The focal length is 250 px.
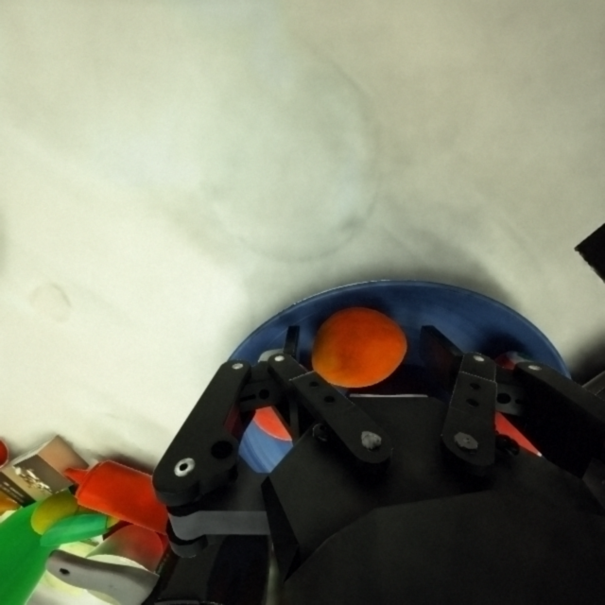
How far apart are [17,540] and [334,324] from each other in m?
0.356

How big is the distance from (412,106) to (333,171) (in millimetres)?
54

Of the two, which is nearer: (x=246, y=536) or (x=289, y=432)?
(x=289, y=432)

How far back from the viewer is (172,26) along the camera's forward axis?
0.444 ft

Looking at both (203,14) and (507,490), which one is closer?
(507,490)

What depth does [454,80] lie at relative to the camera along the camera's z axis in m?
0.136

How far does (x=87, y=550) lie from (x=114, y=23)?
0.498 m

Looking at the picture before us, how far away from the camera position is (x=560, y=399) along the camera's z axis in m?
0.088

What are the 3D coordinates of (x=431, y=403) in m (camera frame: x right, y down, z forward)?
(0.046, 0.036, 0.089)

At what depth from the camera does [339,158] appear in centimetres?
15.1

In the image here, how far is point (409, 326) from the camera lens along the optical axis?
17.8 centimetres

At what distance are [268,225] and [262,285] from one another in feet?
0.137

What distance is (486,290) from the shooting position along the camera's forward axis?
0.172 metres

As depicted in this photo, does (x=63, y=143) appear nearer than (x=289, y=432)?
No

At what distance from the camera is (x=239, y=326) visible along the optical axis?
19.2 centimetres

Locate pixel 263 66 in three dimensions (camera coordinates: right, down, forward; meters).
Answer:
(-0.022, -0.131, 0.139)

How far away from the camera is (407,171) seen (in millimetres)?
151
